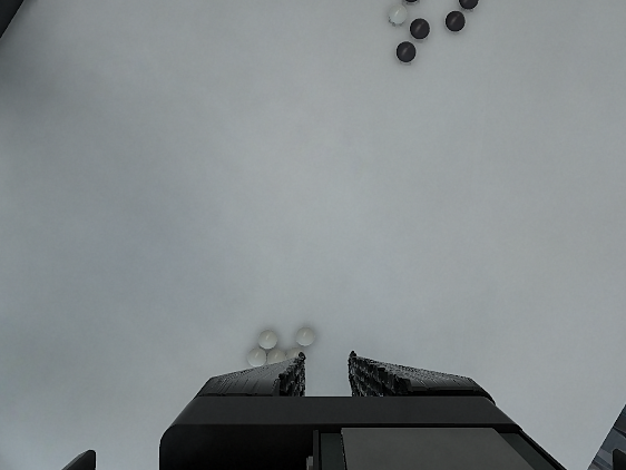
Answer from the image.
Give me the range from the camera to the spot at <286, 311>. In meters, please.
Its depth is about 0.200 m.
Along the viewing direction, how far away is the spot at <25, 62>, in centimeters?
Roughly 20.0 cm.
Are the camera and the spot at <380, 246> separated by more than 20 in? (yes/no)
No.
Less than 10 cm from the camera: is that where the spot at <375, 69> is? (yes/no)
No.
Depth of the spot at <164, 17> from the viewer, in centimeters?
Its depth is about 20.4 cm.
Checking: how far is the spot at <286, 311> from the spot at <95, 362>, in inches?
That's roughly 6.9 in.
